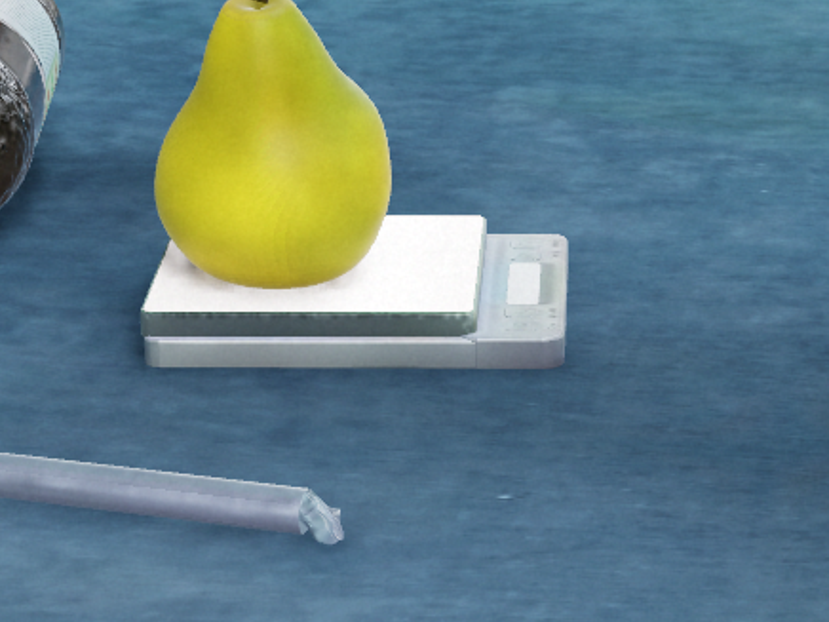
- Of the wrapped straw seen at x=189, y=489 and the digital scale seen at x=499, y=293, which one is farther from the camera?
- The digital scale
- Not the length, the width: how wide is the yellow pear seen at x=244, y=181?
- Approx. 70mm
- Please compute the straight-line distance between the digital scale seen at x=499, y=293 and the yellow pear seen at x=244, y=181.
- Approx. 92mm
